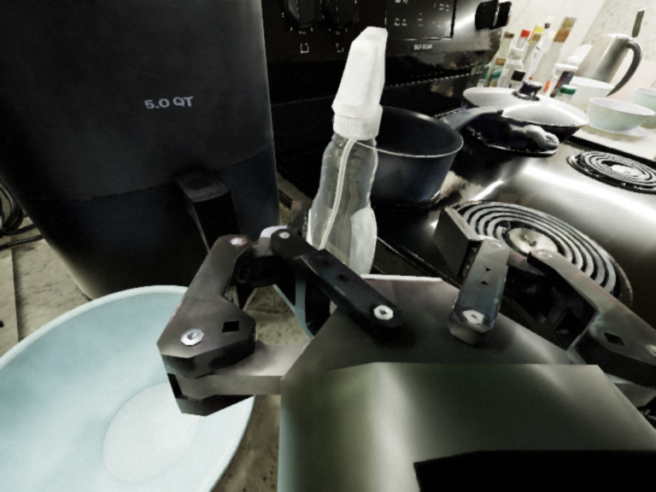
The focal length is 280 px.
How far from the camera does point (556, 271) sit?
0.107m

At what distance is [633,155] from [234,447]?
98.5 centimetres

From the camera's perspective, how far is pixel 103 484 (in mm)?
209

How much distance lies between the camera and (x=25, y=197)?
0.227 metres

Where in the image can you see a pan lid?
(530, 102)

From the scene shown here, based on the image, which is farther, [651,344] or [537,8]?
[537,8]

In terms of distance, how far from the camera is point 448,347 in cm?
7.6

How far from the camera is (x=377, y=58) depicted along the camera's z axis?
0.153 metres

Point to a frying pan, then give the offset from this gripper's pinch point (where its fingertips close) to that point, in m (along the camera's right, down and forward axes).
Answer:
(550, 137), offset (0.324, -0.151, 0.270)

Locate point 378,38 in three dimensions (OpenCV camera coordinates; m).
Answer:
(0.029, -0.119, 0.162)

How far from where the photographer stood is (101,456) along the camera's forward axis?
0.223 meters

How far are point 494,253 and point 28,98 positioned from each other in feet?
0.928

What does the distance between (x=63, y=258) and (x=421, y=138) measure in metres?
0.514

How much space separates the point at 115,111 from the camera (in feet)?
0.669

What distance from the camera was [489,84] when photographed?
0.857 metres

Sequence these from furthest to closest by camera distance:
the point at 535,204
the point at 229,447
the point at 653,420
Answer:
the point at 535,204 → the point at 653,420 → the point at 229,447

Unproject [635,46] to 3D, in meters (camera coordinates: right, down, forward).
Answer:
(1.195, -0.776, 1.098)

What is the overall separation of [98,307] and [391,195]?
1.123 ft

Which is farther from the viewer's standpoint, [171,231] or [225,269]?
[171,231]

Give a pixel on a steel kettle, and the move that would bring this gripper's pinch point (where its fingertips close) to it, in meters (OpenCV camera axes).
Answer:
[597, 67], offset (1.094, -0.723, 0.998)
